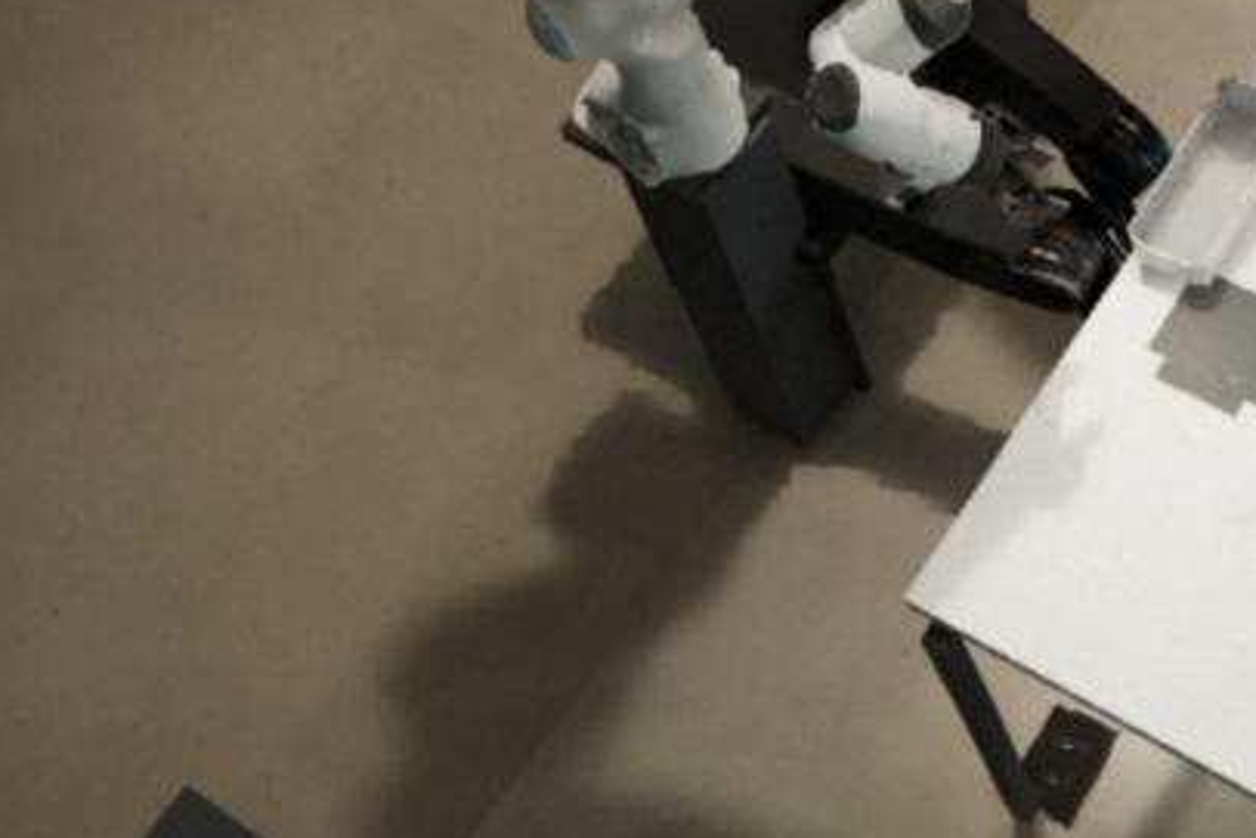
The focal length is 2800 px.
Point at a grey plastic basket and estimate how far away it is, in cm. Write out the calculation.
Position in the image: (1242, 168)
Opposite edges: (1173, 154), (1252, 203)
Size in the image = sqrt((1252 - 1173)^2 + (203 - 154)^2) = 93 px
Physical size: about 11.0 cm
Distance from the camera = focal length * physical size / size in the image = 2800 * 11.0 / 93 = 331.2 cm
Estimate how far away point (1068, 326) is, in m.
4.063
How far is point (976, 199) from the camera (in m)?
3.543
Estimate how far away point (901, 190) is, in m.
2.882
